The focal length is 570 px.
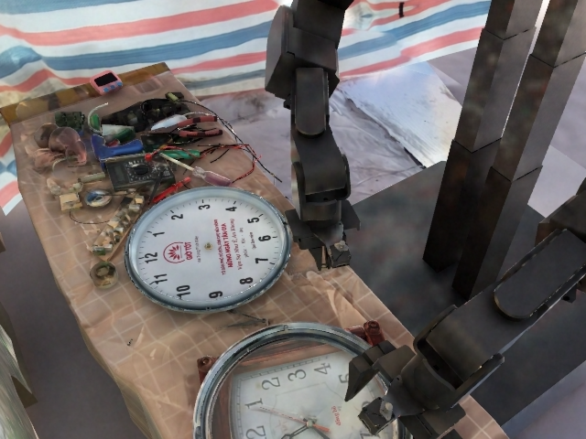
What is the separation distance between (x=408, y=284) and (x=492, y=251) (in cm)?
21.1

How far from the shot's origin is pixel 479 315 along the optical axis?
0.594 m

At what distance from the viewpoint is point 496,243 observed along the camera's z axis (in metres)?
1.124

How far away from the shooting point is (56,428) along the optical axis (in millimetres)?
1297

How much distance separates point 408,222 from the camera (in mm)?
1403

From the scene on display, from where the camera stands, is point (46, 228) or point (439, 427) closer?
point (439, 427)

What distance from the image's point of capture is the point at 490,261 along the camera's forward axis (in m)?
1.164

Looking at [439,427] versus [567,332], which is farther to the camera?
[567,332]

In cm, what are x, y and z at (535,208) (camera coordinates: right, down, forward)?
(74.6, -3.5, 177.0)

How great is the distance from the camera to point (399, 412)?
0.597 meters

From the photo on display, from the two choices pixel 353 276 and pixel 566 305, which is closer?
pixel 353 276

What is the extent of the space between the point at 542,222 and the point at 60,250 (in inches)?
31.41

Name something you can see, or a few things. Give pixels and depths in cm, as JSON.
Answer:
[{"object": "long brown circuit board", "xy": [108, 236], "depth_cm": 105.0}]

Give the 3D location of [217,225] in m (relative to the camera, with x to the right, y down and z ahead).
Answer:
(-0.138, 0.011, 1.054)

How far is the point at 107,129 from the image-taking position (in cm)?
123.4

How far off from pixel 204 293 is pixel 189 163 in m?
0.352

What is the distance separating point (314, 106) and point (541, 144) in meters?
0.409

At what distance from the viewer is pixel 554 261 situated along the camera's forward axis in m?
0.632
